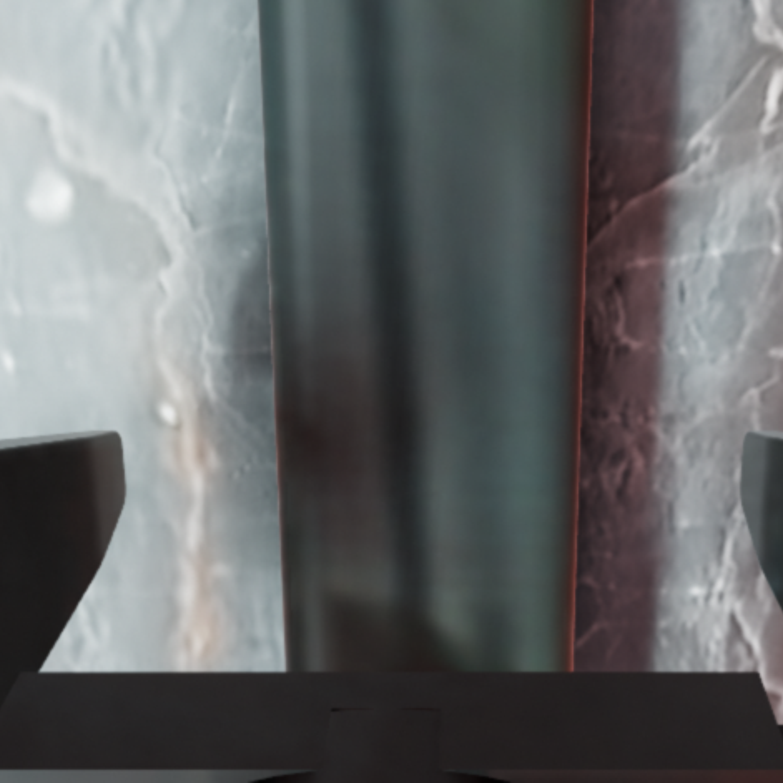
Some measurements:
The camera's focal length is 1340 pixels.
**Question:** Is the pointing axis of your fingers within 3 centimeters of point (x=767, y=17)? Return a boolean.
**Answer:** False

**Question:** Is the pointing axis of your fingers within 3 centimeters of point (x=160, y=97)? Return a boolean.
**Answer:** False

**Question:** How far is point (x=160, y=97) in front of your fingers, counting only the gripper's forward direction? Roughly is fine. Reply in plain English.
**Answer:** Point (x=160, y=97): 2 centimeters.

